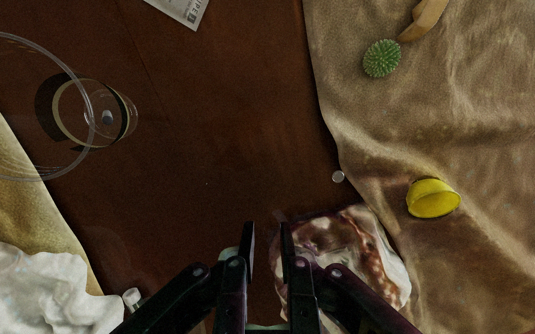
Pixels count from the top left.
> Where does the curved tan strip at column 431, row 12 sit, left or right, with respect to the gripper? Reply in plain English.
To reach the curved tan strip at column 431, row 12, the hand has to go right.
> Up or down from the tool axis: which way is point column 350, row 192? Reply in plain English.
To aim directly at point column 350, row 192, the end effector must shift, in its own frame, down.
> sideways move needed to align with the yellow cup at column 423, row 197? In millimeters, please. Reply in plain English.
The side-to-side move that centers the gripper on the yellow cup at column 423, row 197 is 237 mm to the right.
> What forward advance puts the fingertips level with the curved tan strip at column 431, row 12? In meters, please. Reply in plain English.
Depth-wise, along the approach, the curved tan strip at column 431, row 12 lies in front of the fingers by 0.142 m.
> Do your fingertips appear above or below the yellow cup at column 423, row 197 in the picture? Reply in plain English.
In the picture, the fingertips are below the yellow cup at column 423, row 197.
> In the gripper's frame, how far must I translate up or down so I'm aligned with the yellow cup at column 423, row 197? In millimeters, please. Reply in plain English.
The up/down offset of the yellow cup at column 423, row 197 from the tool axis, in the tool frame, is 45 mm down.
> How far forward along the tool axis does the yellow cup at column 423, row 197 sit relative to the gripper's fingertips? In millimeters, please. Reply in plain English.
Ignoring sideways offset, the yellow cup at column 423, row 197 is ahead of the fingertips along the tool axis by 144 mm.
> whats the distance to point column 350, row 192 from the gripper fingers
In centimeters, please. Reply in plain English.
Right now, point column 350, row 192 is 19.5 cm from the gripper tips.
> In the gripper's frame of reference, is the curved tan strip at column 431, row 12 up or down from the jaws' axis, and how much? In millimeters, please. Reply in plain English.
The TCP, moving up or down in the gripper's own frame to center on the curved tan strip at column 431, row 12, needs to go 190 mm up.
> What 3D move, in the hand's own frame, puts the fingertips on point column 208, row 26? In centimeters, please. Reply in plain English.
Using the gripper's own axes, the move from the fingertips to point column 208, row 26 is 6.7 cm to the left, 17.5 cm up and 13.8 cm forward.
